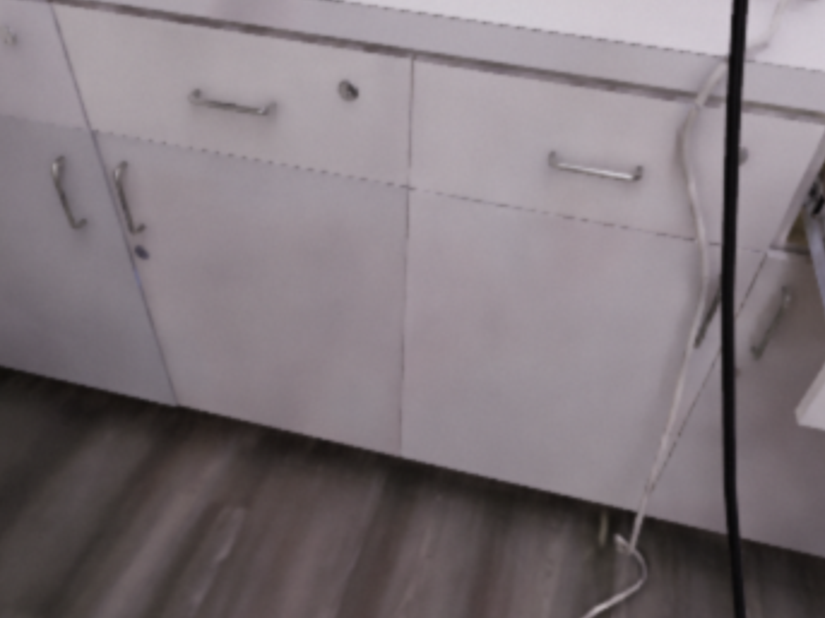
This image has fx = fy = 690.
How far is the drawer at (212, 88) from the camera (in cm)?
90.4
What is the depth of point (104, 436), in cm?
141.1
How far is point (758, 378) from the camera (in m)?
0.957
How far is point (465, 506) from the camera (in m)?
1.343
